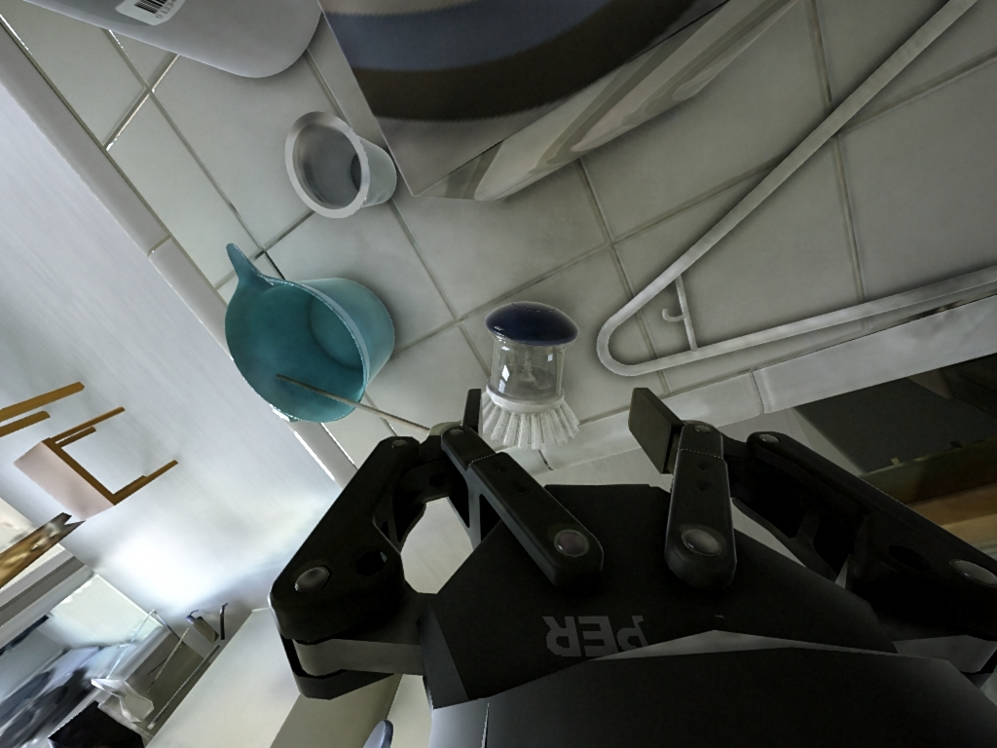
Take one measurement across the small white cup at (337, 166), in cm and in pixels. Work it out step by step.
True size ~ 4.6 cm
Edges: (309, 206), (359, 136)
Size in pixels = sqrt((359 - 309)**2 + (206 - 136)**2) = 86 px
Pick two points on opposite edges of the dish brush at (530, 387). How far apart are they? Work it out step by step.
True size ~ 8.6 cm
Edges: (529, 302), (531, 449)
Size in pixels = sqrt((531 - 529)**2 + (449 - 302)**2) = 147 px
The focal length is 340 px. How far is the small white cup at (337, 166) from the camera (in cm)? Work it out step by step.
Distance from the camera = focal length * true size / size in pixels = 340 * 4.6 / 86 = 18.2 cm
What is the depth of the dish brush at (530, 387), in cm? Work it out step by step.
Distance from the camera = focal length * true size / size in pixels = 340 * 8.6 / 147 = 19.9 cm
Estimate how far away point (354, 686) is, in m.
0.070
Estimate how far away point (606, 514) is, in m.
0.083
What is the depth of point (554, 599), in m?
0.063
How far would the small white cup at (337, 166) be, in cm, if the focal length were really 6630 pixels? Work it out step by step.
Distance from the camera = focal length * true size / size in pixels = 6630 * 4.6 / 86 = 354.6 cm
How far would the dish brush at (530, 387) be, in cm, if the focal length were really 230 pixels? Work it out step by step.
Distance from the camera = focal length * true size / size in pixels = 230 * 8.6 / 147 = 13.5 cm
